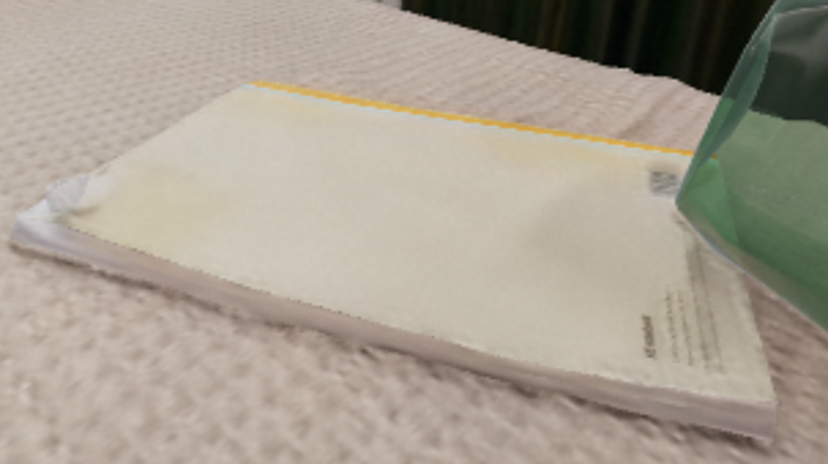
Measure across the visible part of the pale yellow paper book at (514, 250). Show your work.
Actual span ≈ 21.0 cm
Opposite edges: (104, 164), (748, 299)
Apparent span = √((748 - 104)² + (299 - 164)²) = 658 px
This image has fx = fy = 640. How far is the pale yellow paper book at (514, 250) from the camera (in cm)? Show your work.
Distance = focal length · actual span / apparent span = 640 · 21.0 / 658 = 20.4 cm
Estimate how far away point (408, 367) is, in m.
0.158
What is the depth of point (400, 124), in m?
0.274
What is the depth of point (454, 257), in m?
0.189
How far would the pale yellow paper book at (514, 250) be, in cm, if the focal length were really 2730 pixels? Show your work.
Distance = focal length · actual span / apparent span = 2730 · 21.0 / 658 = 87.1 cm
